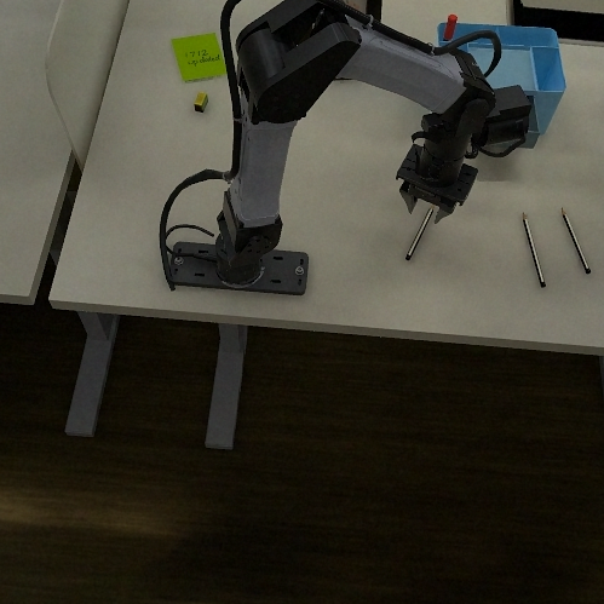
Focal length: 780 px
Question: Between pixel (173,193) and the green sticky note located at (190,64), which is at greater depth?
Answer: The green sticky note located at (190,64) is more distant.

Question: Between pixel (523,139) and pixel (202,507), which is at greater depth?
Answer: Pixel (202,507) is more distant.

Question: how far is pixel (396,525) from the green sticky note located at (190,64) in real life
Answer: That's roughly 1.19 meters.

Question: How far away from the viewer does pixel (279,372) sit?
Answer: 2.12 meters, roughly.

Question: Camera distance of pixel (396,525)?
Answer: Somewhere near 1.92 meters.

Question: Based on this photo, what's the distance between pixel (202,507) and pixel (210,408)?
Answer: That's roughly 0.26 meters.

Question: What distance is pixel (210,408) from the camera at?
Answer: Pixel (210,408) sits about 2.06 meters away.

